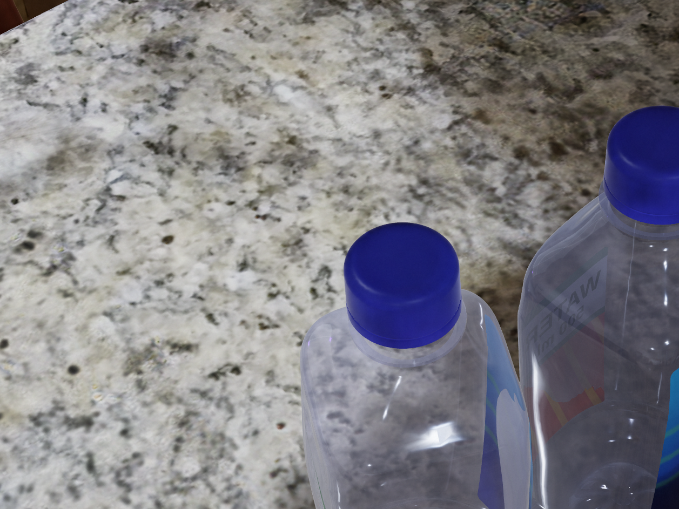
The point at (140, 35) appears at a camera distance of seventy-seven centimetres.
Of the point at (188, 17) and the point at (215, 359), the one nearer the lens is the point at (215, 359).
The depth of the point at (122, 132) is seventy-two centimetres.
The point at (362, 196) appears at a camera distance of sixty-eight centimetres.
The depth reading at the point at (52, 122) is seventy-three centimetres.
